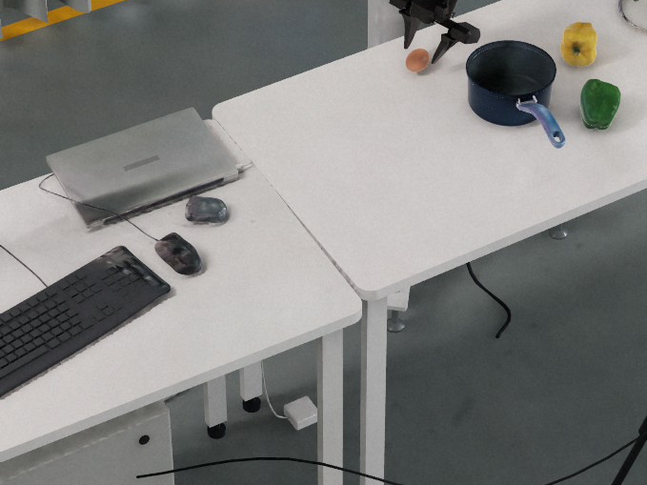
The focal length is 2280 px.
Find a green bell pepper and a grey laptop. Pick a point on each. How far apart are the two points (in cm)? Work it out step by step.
Green bell pepper: at (599, 108), depth ≈ 435.2 cm
Grey laptop: at (188, 158), depth ≈ 427.7 cm
Offset in the image plane ≈ 78.6 cm
Depth offset = 435.2 − 427.7 = 7.5 cm
Distance = √(offset in the image plane² + depth offset²) = √(78.6² + 7.5²) = 79.0 cm
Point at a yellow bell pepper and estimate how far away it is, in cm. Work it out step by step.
Pixel: (572, 50)
Edge pixels: (578, 21), (578, 66)
Size in pixels = 66 − 21 = 45 px
Physical size ≈ 9.3 cm
Depth = focal length × physical size ÷ size in pixels = 2280 × 9.3 ÷ 45 = 471.2 cm
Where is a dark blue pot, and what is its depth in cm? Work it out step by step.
Pixel: (512, 72)
Edge pixels: (468, 102), (551, 91)
Size in pixels = √((551 − 468)² + (102 − 91)²) = 84 px
Physical size ≈ 16.1 cm
Depth = focal length × physical size ÷ size in pixels = 2280 × 16.1 ÷ 84 = 437.0 cm
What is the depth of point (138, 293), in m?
4.000
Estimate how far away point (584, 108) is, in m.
4.359
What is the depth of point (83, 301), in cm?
398.4
